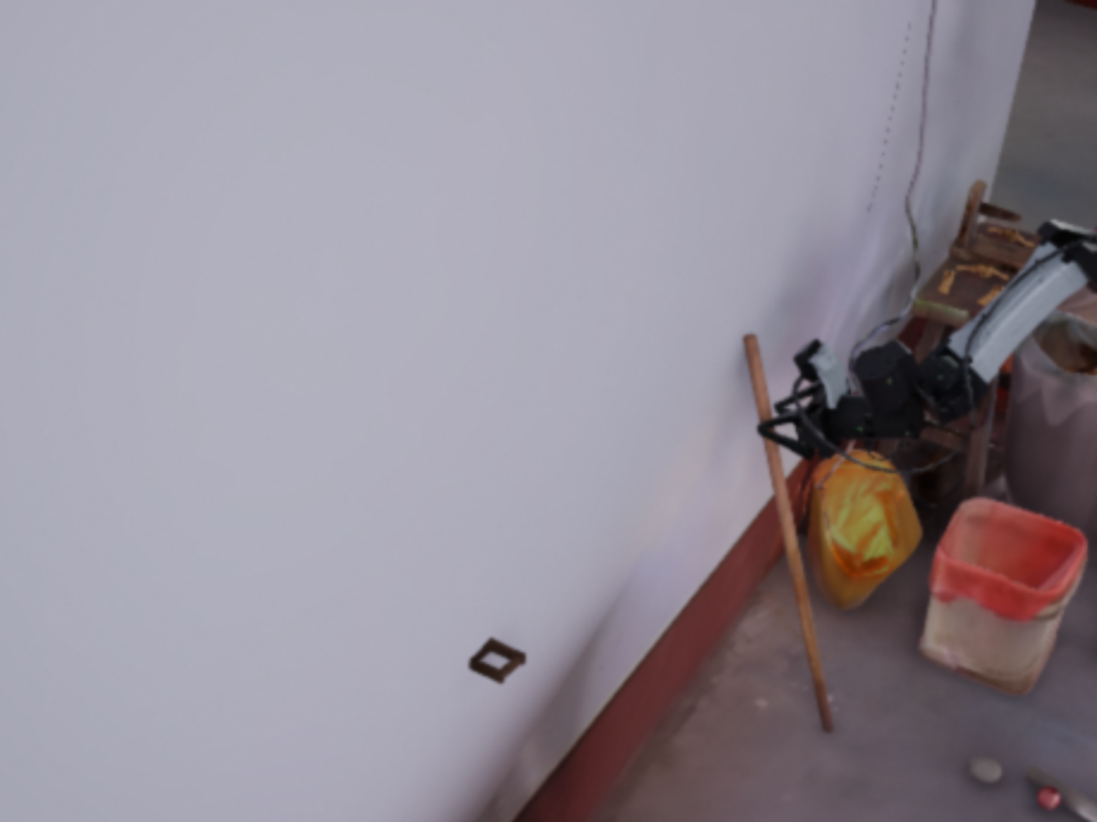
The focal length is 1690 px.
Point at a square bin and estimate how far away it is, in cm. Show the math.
Position in the image: (993, 584)
Edge pixels: (963, 677), (1029, 511)
Size in the image = √((1029 − 963)² + (677 − 511)²) = 179 px
Physical size ≈ 27.2 cm
Depth = focal length × physical size ÷ size in the image = 1690 × 27.2 ÷ 179 = 256.8 cm
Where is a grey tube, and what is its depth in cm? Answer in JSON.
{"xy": [1076, 799], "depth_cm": 228.5}
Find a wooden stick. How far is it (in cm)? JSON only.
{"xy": [806, 605], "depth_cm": 228.3}
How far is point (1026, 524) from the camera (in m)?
2.57
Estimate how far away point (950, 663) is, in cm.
251.3
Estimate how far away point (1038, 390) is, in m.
2.66
